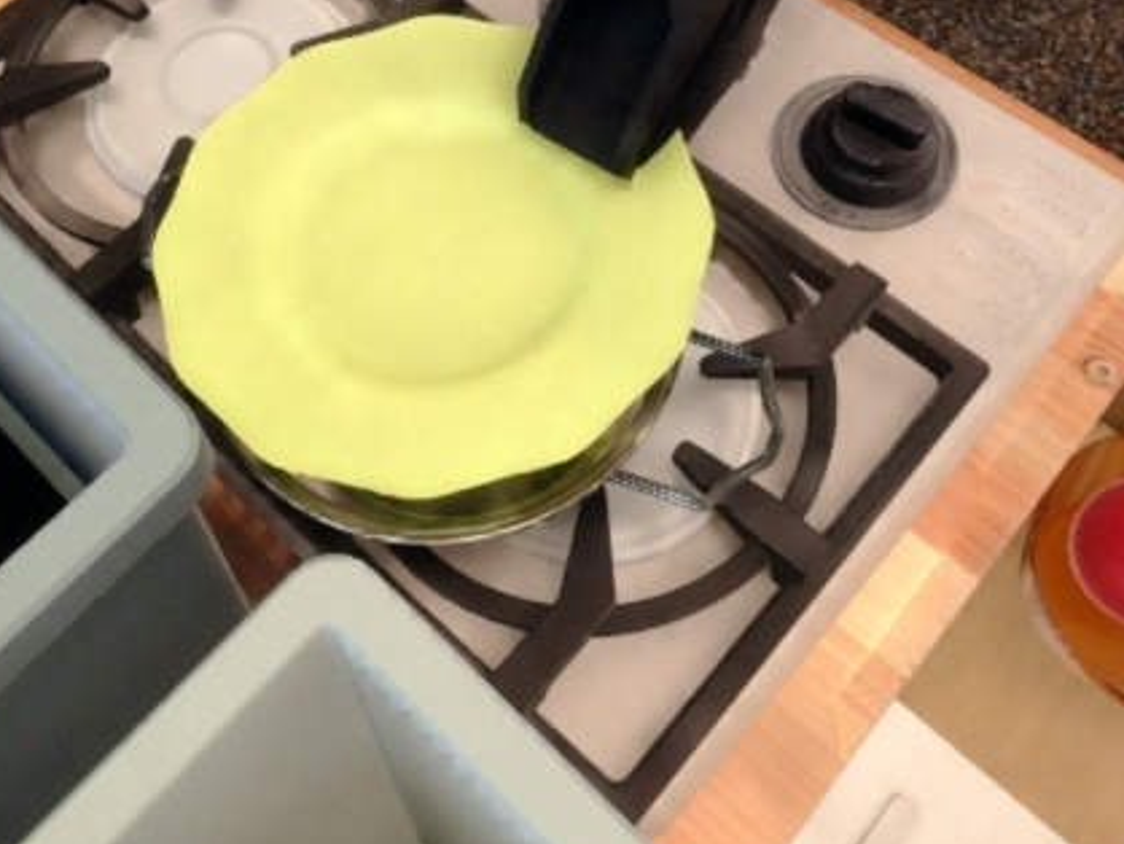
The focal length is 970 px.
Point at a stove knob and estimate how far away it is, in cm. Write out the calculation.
Position in the image: (891, 165)
Endpoints: (825, 99), (919, 193)
Size in pixels = √((919 − 825)² + (193 − 99)²) = 133 px
True size ≈ 3.5 cm
Depth = focal length × true size ÷ size in pixels = 970 × 3.5 ÷ 133 = 25.5 cm
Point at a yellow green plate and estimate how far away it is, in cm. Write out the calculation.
Position in the image: (566, 286)
Endpoints: (243, 443), (546, 140)
Size in pixels = √((546 − 243)² + (443 − 140)²) = 429 px
True size ≈ 7.8 cm
Depth = focal length × true size ÷ size in pixels = 970 × 7.8 ÷ 429 = 17.6 cm
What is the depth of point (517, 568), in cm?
22.3
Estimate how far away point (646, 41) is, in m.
0.17
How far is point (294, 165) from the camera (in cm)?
18.5
